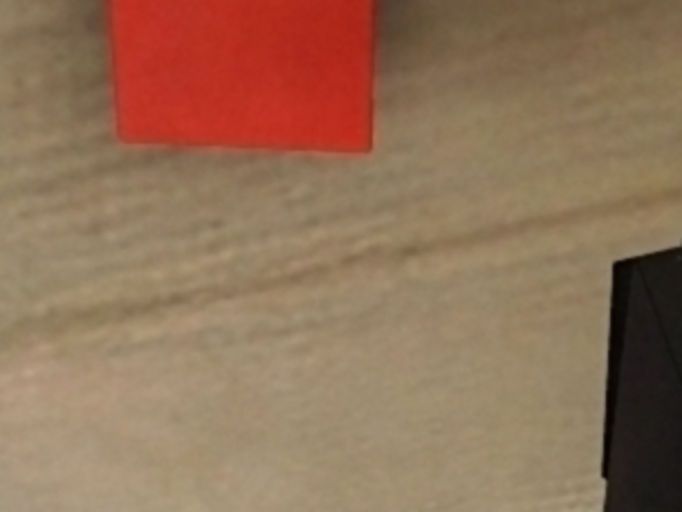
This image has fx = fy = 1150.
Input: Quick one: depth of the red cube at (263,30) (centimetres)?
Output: 12
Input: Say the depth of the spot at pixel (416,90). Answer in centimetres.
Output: 16
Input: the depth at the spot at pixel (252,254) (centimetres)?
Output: 17
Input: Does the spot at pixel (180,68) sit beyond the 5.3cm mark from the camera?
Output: Yes
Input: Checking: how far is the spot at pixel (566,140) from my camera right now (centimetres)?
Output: 16
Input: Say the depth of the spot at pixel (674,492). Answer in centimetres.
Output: 6
